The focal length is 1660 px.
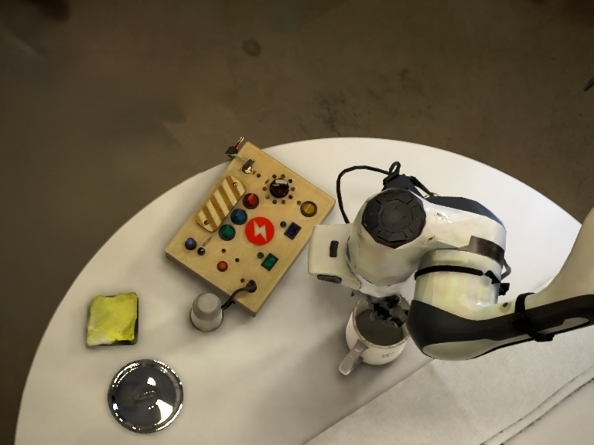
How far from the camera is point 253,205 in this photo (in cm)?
224.6

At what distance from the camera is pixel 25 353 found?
9.652 ft

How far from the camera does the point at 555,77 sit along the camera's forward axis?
3.17 metres

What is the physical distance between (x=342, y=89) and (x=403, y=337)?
991 mm

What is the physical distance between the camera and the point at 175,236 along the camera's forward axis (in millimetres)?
2229

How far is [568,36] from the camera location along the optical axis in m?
3.19

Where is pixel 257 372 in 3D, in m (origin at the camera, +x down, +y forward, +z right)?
(0.201, 2.210, -0.052)

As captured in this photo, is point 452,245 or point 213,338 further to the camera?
point 213,338

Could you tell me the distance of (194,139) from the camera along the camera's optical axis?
10.115 ft

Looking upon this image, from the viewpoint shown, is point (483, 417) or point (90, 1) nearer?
point (483, 417)

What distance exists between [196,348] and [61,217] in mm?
877

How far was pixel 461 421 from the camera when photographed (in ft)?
7.23

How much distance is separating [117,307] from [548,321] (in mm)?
665

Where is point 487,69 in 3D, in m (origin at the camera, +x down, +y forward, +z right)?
(-0.292, 3.163, 0.364)

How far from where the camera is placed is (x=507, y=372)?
2228 millimetres

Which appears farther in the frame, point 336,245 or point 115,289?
point 115,289

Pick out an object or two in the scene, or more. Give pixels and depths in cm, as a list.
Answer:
- steel lid [140, 395]: 217.2 cm
- yellow sponge [119, 328]: 220.1 cm
- wooden busy board [281, 210]: 224.9 cm

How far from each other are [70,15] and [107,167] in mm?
313
